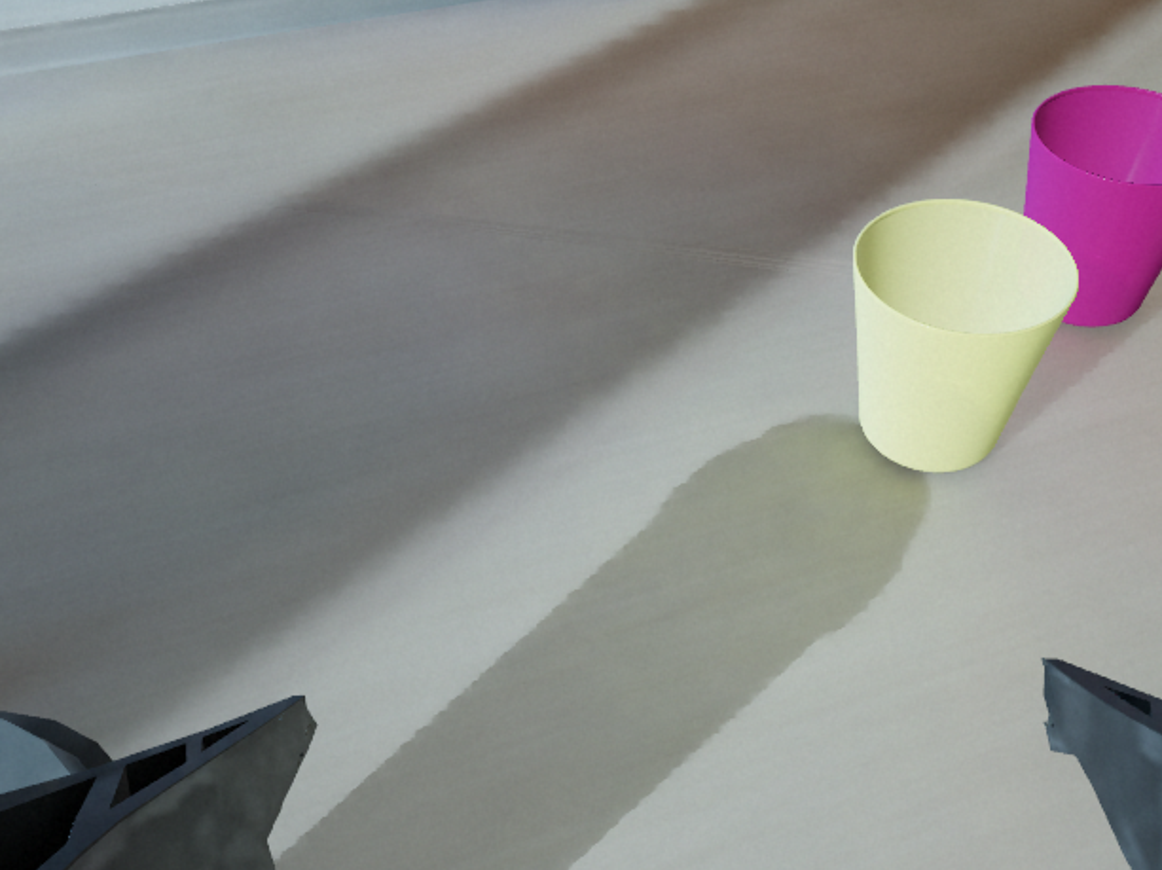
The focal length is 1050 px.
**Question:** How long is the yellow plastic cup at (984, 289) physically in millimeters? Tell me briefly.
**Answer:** Roughly 100 millimeters at its longest.

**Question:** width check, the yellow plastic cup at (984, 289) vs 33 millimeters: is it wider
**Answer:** Yes.

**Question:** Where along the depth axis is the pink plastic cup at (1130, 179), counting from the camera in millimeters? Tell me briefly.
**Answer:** That's 464 millimeters.

